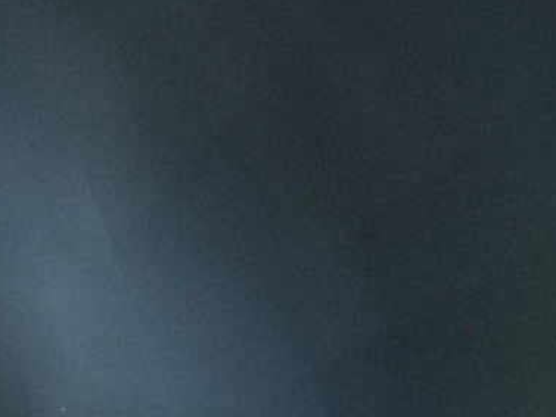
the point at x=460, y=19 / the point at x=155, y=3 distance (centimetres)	11.8
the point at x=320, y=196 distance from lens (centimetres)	86.0
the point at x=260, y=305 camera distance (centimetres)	90.5
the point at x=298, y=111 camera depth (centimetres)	85.1
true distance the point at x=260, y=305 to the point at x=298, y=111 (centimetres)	6.9
